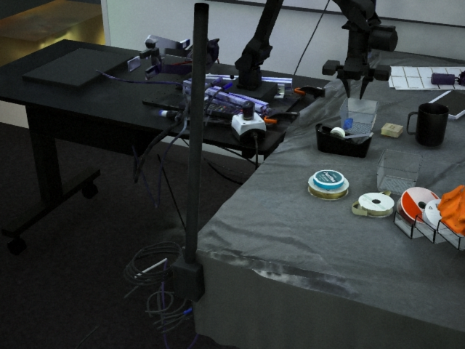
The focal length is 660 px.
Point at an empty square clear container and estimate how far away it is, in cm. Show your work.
Pixel: (397, 171)
Edge pixels: (377, 168), (417, 176)
Size in pixels = √((417 - 377)² + (176 - 168)²) = 41 px
True size ≈ 9.6 cm
Distance = focal length · true size / size in pixels = 660 · 9.6 / 41 = 154.5 cm
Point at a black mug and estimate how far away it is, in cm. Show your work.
Pixel: (437, 122)
Edge pixels: (422, 145), (430, 103)
Size in pixels = √((430 - 422)² + (145 - 103)²) = 43 px
True size ≈ 12.4 cm
Distance = focal length · true size / size in pixels = 660 · 12.4 / 43 = 190.3 cm
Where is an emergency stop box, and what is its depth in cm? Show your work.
Pixel: (245, 122)
Edge pixels: (244, 101), (250, 140)
Size in pixels = √((250 - 244)² + (140 - 101)²) = 39 px
True size ≈ 11.1 cm
Distance = focal length · true size / size in pixels = 660 · 11.1 / 39 = 187.8 cm
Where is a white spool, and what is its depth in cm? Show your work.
Pixel: (373, 209)
Edge pixels: (352, 208), (394, 203)
Size in pixels = √((394 - 352)² + (208 - 203)²) = 42 px
True size ≈ 10.0 cm
Distance = focal length · true size / size in pixels = 660 · 10.0 / 42 = 157.1 cm
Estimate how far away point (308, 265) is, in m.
1.382
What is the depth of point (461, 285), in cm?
131.8
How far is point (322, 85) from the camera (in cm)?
227.7
